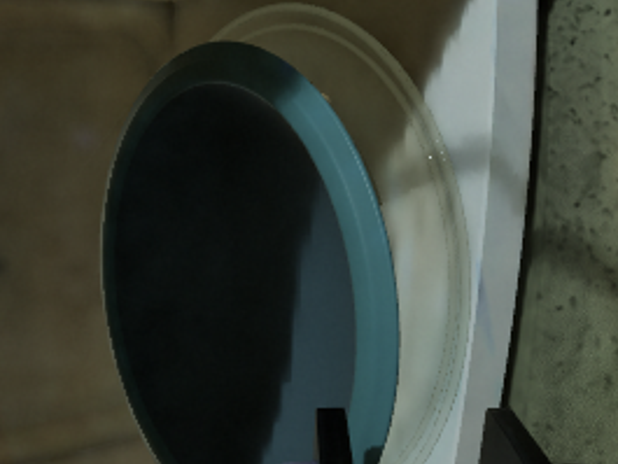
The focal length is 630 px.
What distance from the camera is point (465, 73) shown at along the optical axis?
0.767 ft

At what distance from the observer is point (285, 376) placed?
0.975ft

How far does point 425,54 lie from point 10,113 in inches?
10.67

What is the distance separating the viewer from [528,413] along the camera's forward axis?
276 millimetres

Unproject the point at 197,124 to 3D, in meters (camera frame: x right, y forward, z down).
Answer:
(-0.053, 0.295, -0.052)

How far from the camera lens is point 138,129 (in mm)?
301

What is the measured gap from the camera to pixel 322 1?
0.295 metres

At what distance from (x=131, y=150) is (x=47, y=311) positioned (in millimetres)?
165

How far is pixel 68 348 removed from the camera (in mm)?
423

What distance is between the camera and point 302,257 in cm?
29.1

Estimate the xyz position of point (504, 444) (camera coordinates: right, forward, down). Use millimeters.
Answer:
(48, 142, 50)

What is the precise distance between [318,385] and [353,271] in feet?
0.323

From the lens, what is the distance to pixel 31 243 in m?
0.397

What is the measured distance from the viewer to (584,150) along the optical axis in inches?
9.82

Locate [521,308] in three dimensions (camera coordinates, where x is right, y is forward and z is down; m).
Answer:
(0.098, 0.279, 0.034)
